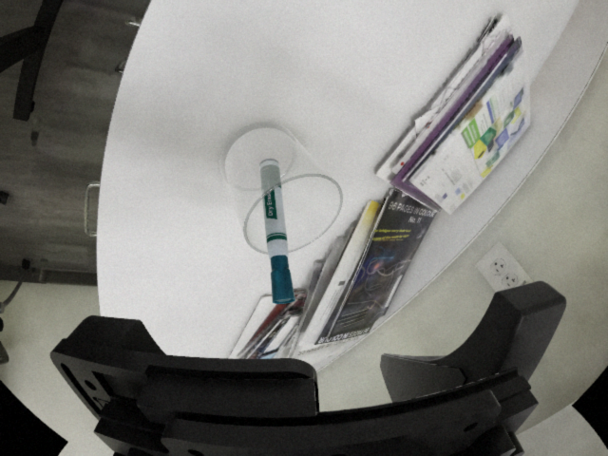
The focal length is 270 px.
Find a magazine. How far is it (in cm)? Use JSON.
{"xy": [506, 56], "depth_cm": 23.3}
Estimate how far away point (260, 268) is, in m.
0.40
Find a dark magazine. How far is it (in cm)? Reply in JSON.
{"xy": [391, 241], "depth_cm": 46.1}
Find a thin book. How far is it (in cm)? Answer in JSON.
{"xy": [474, 132], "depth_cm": 30.5}
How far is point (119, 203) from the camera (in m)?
0.21
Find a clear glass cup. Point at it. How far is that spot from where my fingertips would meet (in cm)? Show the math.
Where the fingertips would meet: pixel (319, 366), depth ~ 14.8 cm
Clear glass cup: pixel (315, 196), depth ~ 24.5 cm
Ahead = object depth - fingertip depth = 24.5 - 14.8 = 9.7 cm
Right of the fingertips ~ 0.2 cm
Down from the fingertips ~ -11.1 cm
Straight-line distance = sqrt(ahead**2 + right**2 + down**2) = sqrt(9.7**2 + 0.2**2 + (-11.1)**2) = 14.7 cm
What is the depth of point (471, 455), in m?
0.03
